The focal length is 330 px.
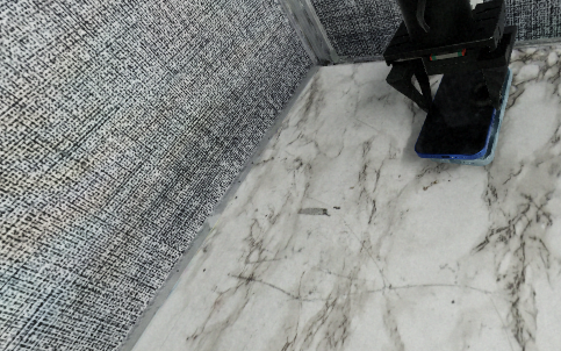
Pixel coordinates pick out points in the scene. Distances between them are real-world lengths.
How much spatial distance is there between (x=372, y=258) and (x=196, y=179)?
0.30m

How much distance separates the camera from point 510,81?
34.0 centimetres

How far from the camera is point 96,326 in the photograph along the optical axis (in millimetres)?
454

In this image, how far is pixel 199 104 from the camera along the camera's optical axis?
1.681 feet

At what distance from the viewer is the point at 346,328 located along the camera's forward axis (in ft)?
0.99

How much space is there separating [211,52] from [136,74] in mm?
116

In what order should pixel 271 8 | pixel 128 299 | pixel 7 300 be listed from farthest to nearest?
pixel 271 8
pixel 128 299
pixel 7 300

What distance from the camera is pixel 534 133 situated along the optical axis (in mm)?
300

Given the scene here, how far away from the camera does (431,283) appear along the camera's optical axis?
0.28 meters

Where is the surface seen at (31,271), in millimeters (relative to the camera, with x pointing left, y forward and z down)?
(249, 411, 96)

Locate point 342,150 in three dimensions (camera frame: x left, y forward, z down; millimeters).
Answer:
(-87, 440, -35)

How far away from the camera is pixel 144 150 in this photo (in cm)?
47.0

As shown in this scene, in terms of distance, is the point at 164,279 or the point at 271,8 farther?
the point at 271,8

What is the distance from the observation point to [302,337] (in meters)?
0.32

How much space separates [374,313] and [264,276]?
13.7 centimetres

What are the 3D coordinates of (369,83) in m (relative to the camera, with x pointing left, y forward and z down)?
(-0.144, 0.497, -0.148)

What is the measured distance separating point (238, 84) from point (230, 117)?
5.8 centimetres

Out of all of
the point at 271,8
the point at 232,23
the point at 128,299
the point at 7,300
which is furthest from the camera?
the point at 271,8

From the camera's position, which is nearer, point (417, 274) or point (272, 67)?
point (417, 274)

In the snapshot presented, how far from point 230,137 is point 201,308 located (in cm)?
25.3

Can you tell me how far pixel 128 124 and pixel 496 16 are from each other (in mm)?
427

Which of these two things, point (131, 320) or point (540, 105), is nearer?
point (540, 105)

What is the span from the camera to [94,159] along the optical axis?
43.4 centimetres
